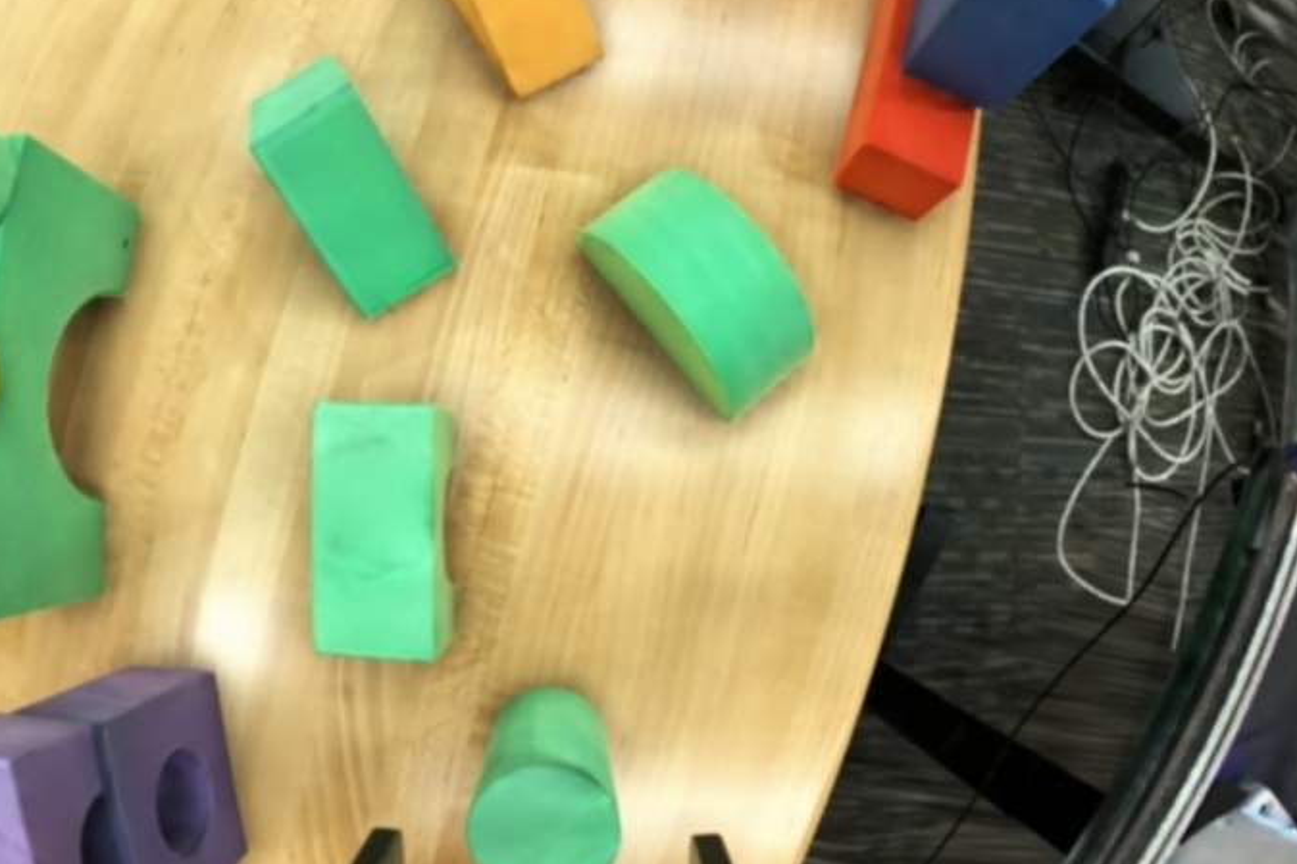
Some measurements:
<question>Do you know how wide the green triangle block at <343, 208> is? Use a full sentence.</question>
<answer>From the image, the width of the green triangle block at <343, 208> is estimated at 0.037 m.</answer>
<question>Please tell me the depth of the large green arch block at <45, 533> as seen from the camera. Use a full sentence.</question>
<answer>From where the picture was taken, the large green arch block at <45, 533> is about 0.205 m away.</answer>
